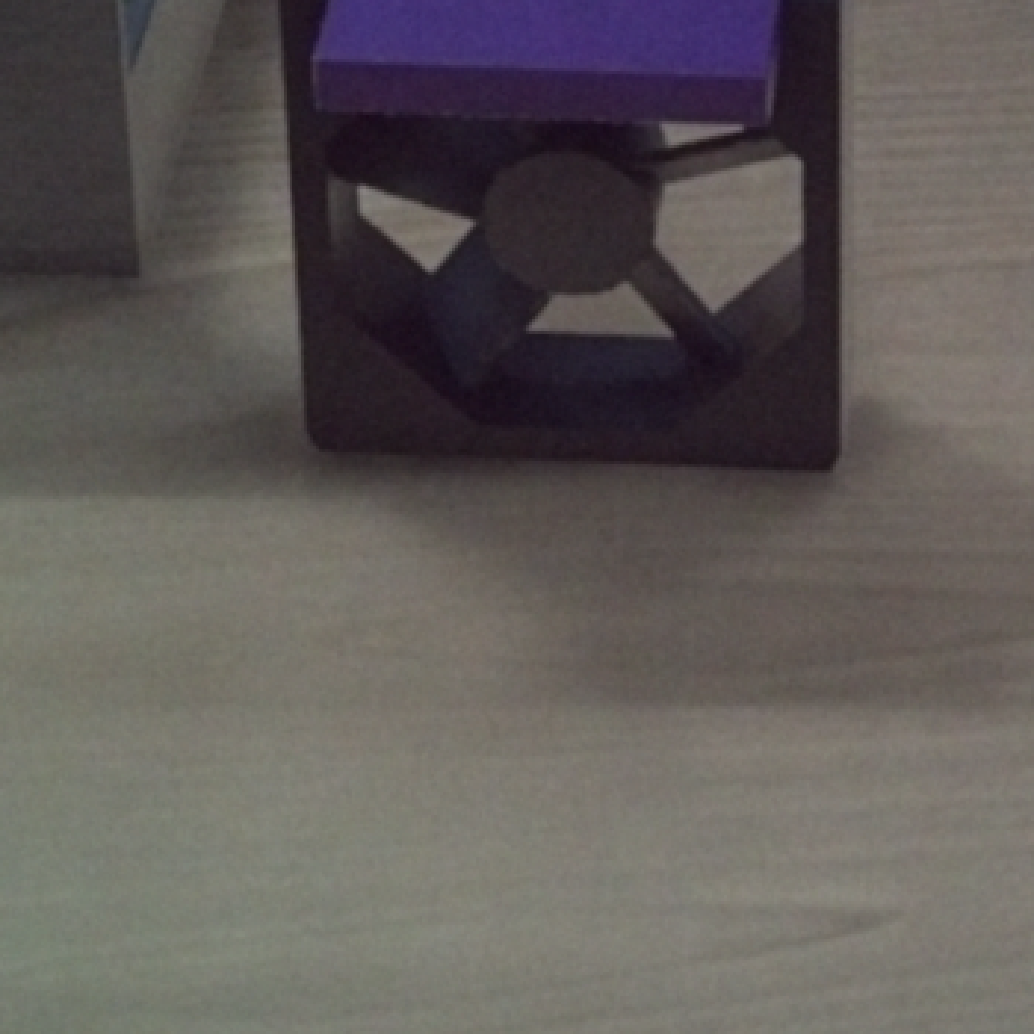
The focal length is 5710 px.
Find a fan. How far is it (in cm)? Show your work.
Pixel: (527, 113)
Edges: (289, 170), (853, 191)
Span in the image = √((853 − 289)² + (191 − 170)²) = 564 px
Real span ≈ 5.7 cm
Depth = focal length × real span / span in the image = 5710 × 5.7 / 564 = 57.7 cm
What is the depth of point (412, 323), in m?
0.595
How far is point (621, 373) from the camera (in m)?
0.601
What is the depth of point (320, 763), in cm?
55.5
